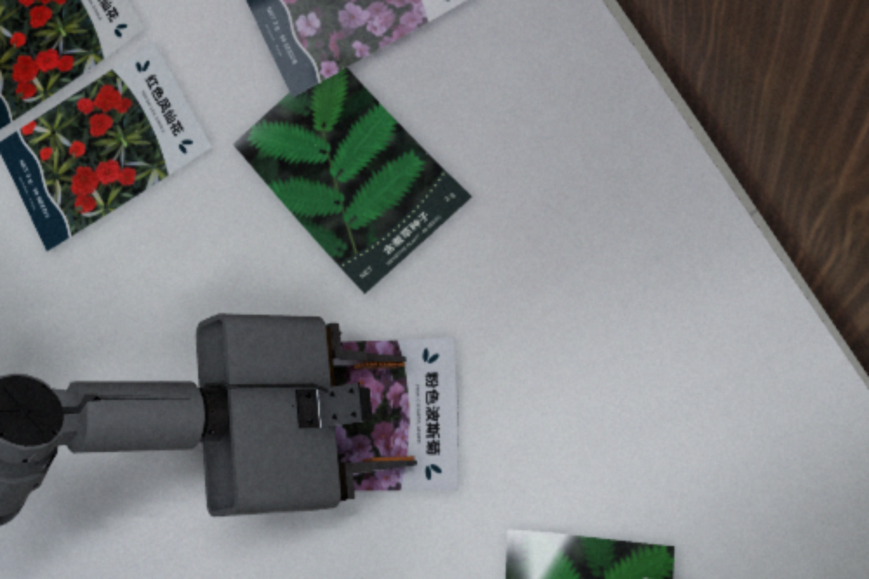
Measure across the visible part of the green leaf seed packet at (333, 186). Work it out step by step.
True size ≈ 11.3 cm
Edge pixels: (297, 220), (401, 125)
Size in the image = √((401 − 297)² + (220 − 125)²) = 141 px
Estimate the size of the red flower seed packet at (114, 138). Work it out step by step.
True size ≈ 16.9 cm
Edge pixels: (22, 198), (183, 94)
Size in the image = √((183 − 22)² + (198 − 94)²) = 192 px
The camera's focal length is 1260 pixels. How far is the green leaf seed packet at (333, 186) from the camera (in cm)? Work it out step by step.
Depth = focal length × true size / size in the image = 1260 × 11.3 / 141 = 101.0 cm
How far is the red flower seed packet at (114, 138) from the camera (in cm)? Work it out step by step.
Depth = focal length × true size / size in the image = 1260 × 16.9 / 192 = 110.9 cm
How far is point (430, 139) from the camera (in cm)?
100.5
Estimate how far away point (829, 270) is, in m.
0.86
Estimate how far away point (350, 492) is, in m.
0.89
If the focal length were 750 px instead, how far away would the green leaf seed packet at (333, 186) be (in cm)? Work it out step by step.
Depth = focal length × true size / size in the image = 750 × 11.3 / 141 = 60.1 cm
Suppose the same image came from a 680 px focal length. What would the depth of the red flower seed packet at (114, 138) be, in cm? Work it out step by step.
Depth = focal length × true size / size in the image = 680 × 16.9 / 192 = 59.9 cm
